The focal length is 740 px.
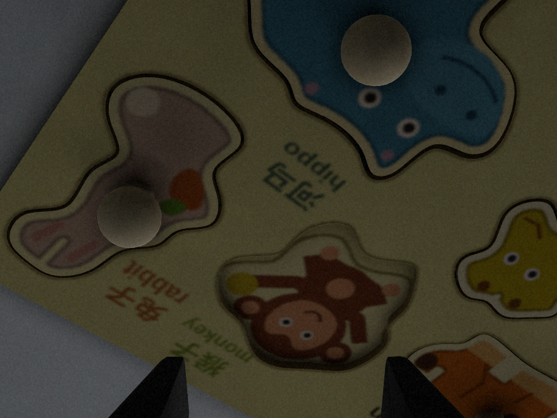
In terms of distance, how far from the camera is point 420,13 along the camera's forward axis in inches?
5.36

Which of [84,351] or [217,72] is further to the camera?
[84,351]

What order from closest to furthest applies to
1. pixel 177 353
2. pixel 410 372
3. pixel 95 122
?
pixel 410 372 < pixel 95 122 < pixel 177 353

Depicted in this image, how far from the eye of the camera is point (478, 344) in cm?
17.7

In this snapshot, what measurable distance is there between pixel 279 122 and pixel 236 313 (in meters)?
0.05

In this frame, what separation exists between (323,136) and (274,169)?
12 mm

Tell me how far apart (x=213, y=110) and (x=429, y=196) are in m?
0.05

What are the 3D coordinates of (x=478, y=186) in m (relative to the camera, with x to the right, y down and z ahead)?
(0.042, -0.005, 0.155)

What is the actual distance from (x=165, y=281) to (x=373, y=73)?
0.07m

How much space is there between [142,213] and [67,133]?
23mm

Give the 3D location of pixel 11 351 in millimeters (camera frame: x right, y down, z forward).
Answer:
(-66, 35, 183)

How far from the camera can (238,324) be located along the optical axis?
17.3cm

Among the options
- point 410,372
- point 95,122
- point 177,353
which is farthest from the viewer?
point 177,353

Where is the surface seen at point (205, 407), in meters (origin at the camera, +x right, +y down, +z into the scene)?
(-0.019, 0.052, 0.194)

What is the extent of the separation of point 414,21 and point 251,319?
3.12 inches

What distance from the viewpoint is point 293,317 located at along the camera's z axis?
0.17m

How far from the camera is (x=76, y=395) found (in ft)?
0.63

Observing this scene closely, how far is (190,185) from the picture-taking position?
0.504 ft

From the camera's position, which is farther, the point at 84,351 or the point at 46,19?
the point at 84,351

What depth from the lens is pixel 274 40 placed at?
13.8 centimetres

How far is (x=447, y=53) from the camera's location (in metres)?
0.14

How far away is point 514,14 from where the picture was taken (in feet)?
0.45

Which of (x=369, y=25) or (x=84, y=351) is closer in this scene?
(x=369, y=25)
